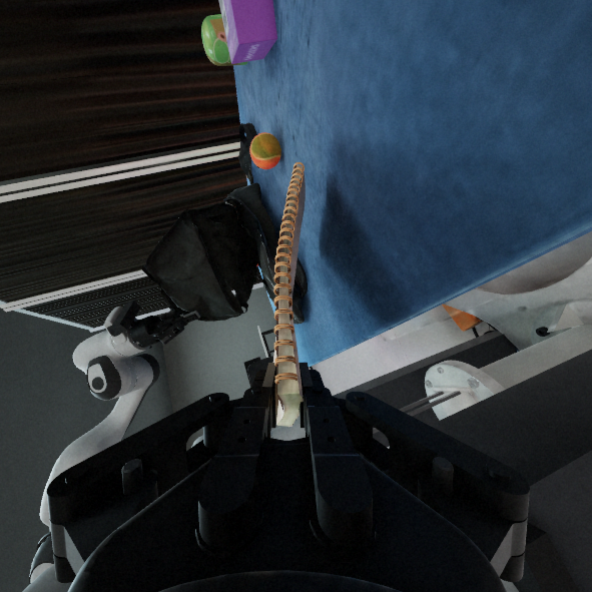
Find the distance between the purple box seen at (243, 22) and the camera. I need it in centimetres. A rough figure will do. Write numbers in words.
Twenty-four centimetres.
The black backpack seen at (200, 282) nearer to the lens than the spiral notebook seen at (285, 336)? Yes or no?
No.
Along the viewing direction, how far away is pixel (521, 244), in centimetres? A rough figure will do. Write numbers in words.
Ten centimetres.
